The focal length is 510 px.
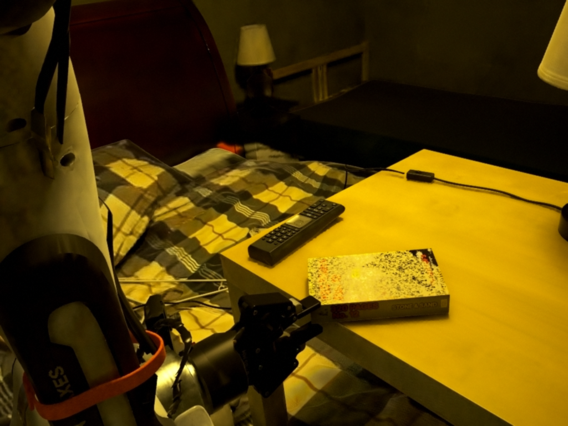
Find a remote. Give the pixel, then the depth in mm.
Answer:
[317, 212], 843 mm

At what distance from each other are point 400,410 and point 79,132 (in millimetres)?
872

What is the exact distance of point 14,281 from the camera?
261mm

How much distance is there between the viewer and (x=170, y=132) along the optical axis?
90.42 inches

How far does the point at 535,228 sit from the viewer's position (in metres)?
0.79

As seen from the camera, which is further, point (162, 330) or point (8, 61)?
point (162, 330)

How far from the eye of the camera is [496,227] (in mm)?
803

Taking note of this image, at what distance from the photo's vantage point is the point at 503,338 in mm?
586

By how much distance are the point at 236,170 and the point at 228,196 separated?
1.073 feet

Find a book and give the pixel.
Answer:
(378, 278)

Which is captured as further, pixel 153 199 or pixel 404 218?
pixel 153 199

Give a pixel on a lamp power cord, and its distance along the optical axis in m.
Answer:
(417,176), 0.968 m

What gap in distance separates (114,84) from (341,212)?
5.213 feet

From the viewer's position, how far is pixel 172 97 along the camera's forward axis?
7.529ft

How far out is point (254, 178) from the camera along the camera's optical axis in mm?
1967

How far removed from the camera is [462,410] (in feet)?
1.73

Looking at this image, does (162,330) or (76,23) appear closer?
(162,330)

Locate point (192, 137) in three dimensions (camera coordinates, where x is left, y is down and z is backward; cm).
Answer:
(42.5, -35.1, -238.0)

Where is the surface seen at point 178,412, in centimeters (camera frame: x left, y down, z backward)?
(10.2, 19.3, -49.7)

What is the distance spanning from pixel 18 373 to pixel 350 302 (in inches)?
14.22
